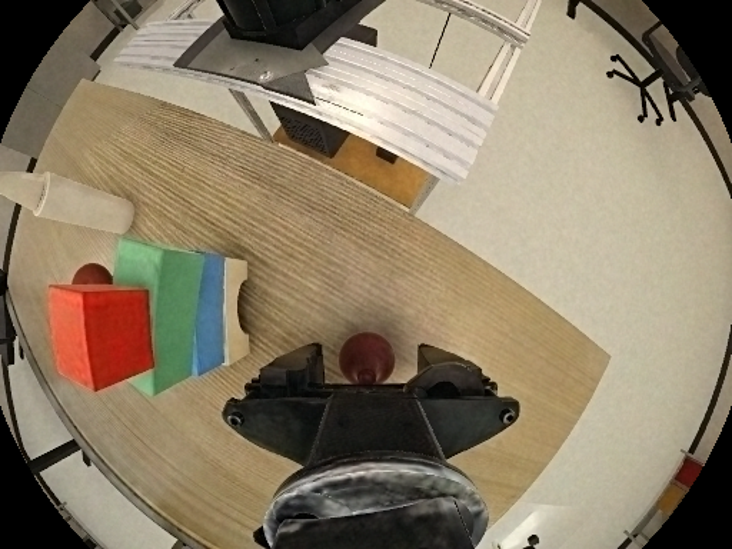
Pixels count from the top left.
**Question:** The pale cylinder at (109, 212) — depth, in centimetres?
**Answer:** Approx. 13.2 cm.

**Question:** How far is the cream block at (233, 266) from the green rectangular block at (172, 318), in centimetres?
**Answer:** Approx. 6.1 cm.

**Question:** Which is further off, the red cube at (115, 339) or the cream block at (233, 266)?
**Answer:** The cream block.

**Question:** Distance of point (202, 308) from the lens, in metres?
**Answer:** Approx. 0.107 m.

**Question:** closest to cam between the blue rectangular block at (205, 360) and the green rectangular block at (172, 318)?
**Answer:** The green rectangular block.

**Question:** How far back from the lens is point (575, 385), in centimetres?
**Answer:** Approx. 15.6 cm.

